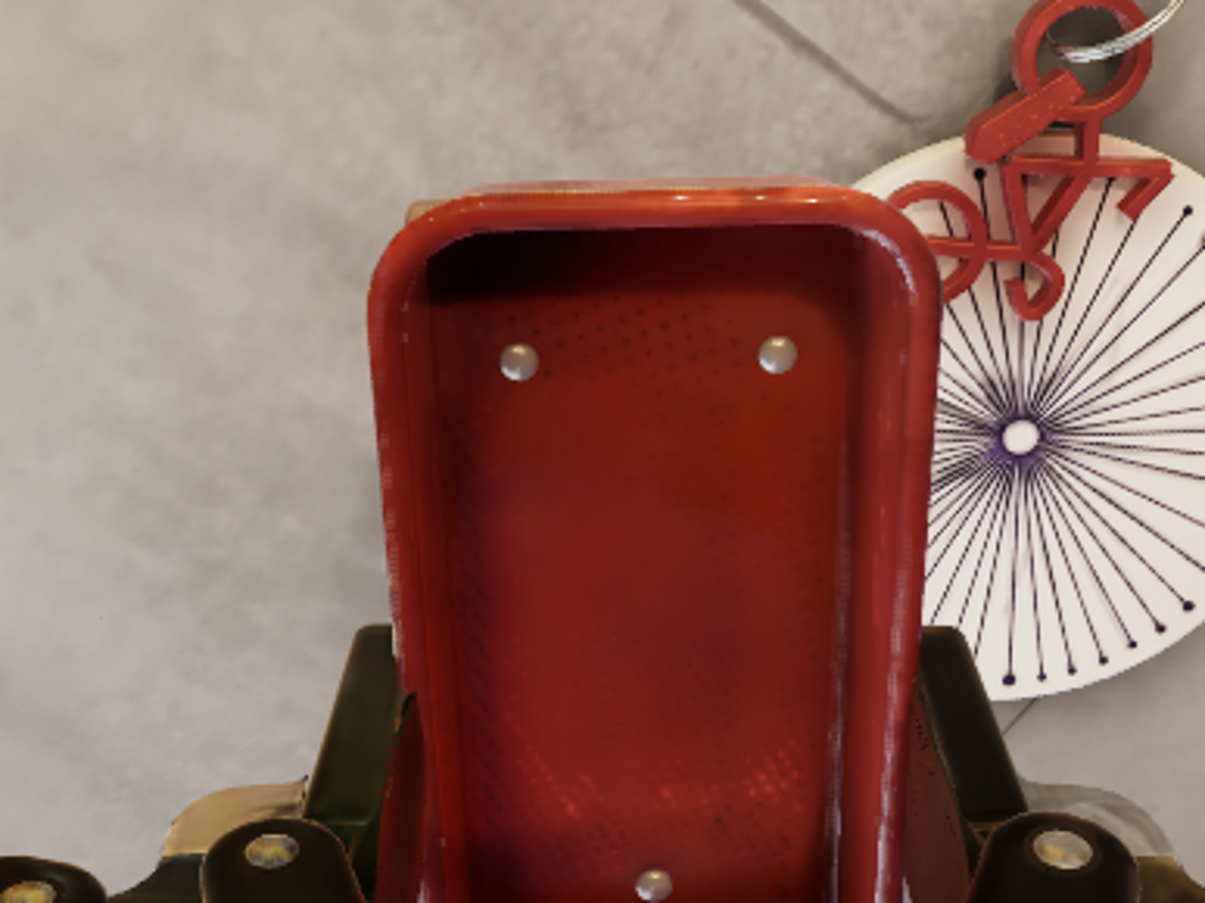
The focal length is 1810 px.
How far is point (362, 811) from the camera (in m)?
0.153
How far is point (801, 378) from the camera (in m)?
0.177
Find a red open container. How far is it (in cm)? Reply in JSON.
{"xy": [596, 505], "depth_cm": 18.2}
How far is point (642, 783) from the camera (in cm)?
19.8
